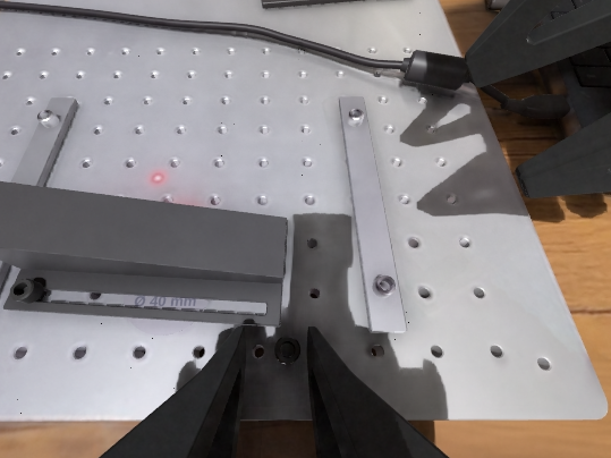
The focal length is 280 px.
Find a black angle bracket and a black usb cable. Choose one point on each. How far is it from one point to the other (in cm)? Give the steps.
Black angle bracket: at (138, 236), depth ≈ 11.5 cm
Black usb cable: at (439, 65), depth ≈ 16.7 cm
Gap across the image ≈ 18.5 cm
Depth gap = 16.7 - 11.5 = 5.2 cm
Total distance = √(gap across the image² + depth gap²) = √(18.5² + 5.2²) = 19.2 cm
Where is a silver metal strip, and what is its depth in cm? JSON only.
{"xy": [380, 263], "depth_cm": 12.9}
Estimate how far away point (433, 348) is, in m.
0.124
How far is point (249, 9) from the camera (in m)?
0.221
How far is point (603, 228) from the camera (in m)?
0.155
